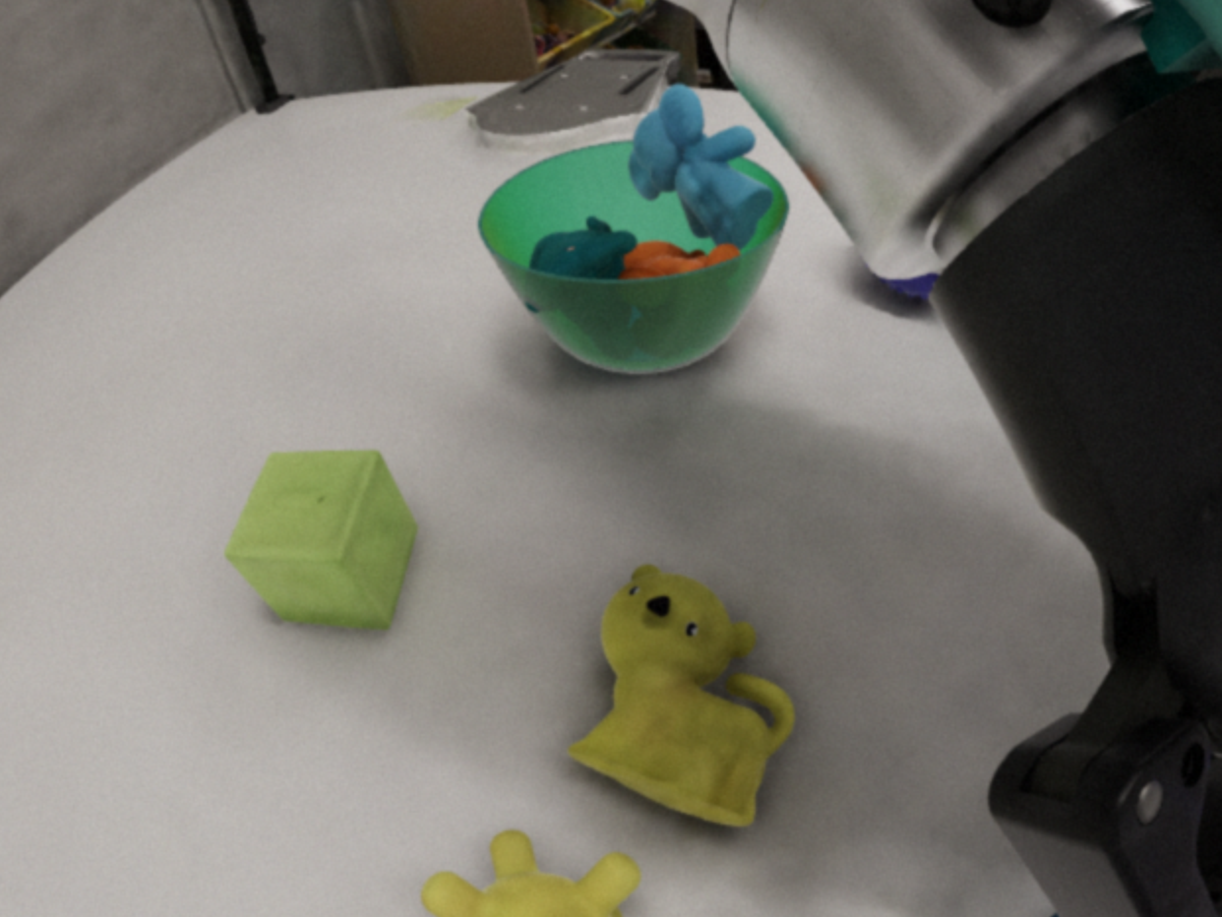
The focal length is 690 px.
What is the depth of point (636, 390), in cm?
34.3
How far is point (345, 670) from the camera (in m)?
0.274
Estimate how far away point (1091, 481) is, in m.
0.075
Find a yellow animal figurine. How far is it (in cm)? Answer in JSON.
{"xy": [664, 764], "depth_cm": 19.5}
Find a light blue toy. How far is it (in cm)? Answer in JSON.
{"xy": [675, 134], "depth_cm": 30.4}
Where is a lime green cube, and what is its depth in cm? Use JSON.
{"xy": [355, 514], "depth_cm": 25.4}
